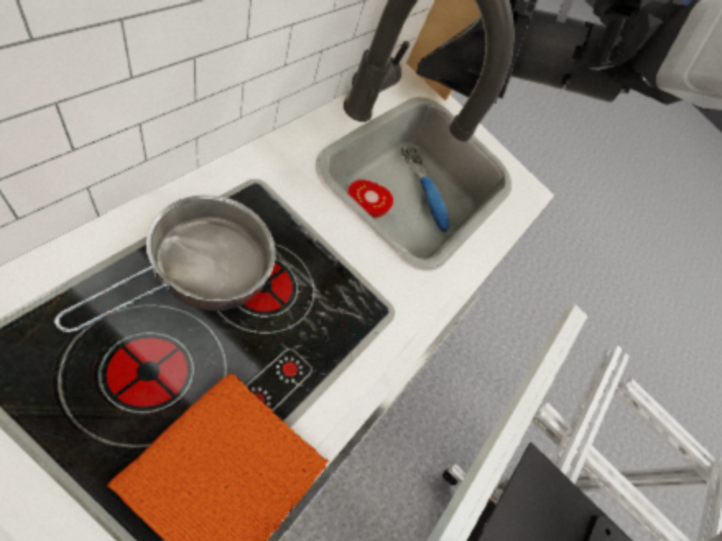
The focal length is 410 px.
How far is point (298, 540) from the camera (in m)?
0.87
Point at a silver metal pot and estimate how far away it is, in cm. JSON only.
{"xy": [206, 257], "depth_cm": 34.9}
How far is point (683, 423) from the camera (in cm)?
144.1
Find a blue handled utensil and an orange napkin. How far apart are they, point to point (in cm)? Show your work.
Blue handled utensil: at (435, 194), depth ~ 55.5 cm
Orange napkin: at (260, 471), depth ~ 29.5 cm
Gap across the image ~ 33.1 cm
Depth gap = 55.5 - 29.5 = 26.0 cm
Straight-line distance = sqrt(gap across the image**2 + depth gap**2) = sqrt(33.1**2 + 26.0**2) = 42.1 cm
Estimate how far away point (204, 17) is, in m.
0.27
